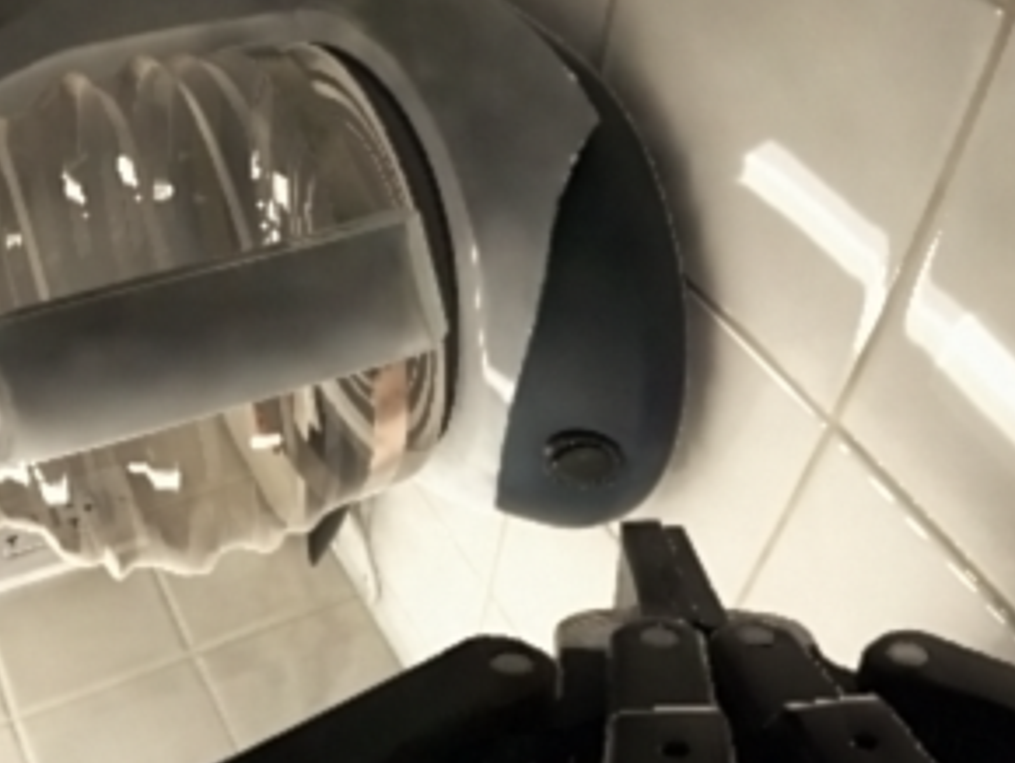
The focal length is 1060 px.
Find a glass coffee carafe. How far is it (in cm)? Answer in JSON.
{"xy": [229, 288], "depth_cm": 19.1}
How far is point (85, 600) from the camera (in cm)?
59.9
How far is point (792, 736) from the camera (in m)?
0.096
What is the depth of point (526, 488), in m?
0.310
